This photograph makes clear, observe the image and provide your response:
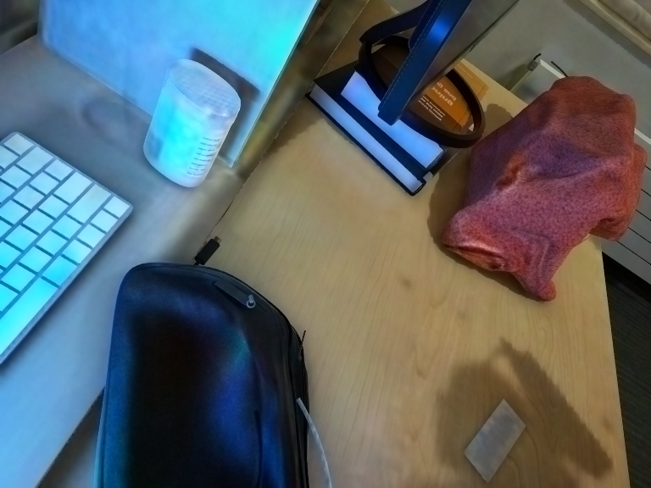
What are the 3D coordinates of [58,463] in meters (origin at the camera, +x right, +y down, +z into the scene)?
(-0.176, 0.145, 0.344)

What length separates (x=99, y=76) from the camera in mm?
525

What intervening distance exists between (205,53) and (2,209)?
0.213 m

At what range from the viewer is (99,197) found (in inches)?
17.56

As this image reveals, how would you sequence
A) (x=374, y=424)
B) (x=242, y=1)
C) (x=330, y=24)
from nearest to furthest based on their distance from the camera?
(x=242, y=1) < (x=374, y=424) < (x=330, y=24)

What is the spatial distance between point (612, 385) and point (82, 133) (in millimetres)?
688

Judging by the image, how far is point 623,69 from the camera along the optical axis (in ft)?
6.030

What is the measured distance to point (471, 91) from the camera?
76.2 cm

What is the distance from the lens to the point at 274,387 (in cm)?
39.5

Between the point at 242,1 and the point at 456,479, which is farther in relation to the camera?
the point at 456,479

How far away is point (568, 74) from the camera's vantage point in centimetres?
190.1

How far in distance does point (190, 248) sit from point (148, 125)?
0.485ft

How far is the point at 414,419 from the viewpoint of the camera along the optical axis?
49.8 centimetres

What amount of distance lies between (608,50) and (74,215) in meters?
1.935

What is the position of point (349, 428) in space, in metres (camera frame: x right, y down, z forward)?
(0.021, 0.163, 0.461)

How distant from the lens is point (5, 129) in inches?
17.67

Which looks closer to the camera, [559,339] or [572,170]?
[572,170]
